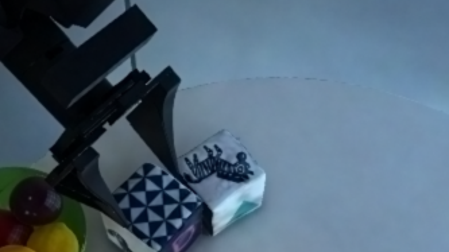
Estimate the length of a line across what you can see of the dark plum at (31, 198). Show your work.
Physical span ≈ 5.2 cm
Opposite edges: (17, 183), (53, 222)
Span in the image = √((53 - 17)² + (222 - 183)²) = 53 px
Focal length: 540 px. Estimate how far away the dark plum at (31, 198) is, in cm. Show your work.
Depth = focal length × physical span / span in the image = 540 × 5.2 / 53 = 53.0 cm
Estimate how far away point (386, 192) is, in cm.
69.8
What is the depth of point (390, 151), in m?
0.73
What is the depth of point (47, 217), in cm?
54.1
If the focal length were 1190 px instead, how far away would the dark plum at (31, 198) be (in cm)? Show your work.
Depth = focal length × physical span / span in the image = 1190 × 5.2 / 53 = 116.8 cm
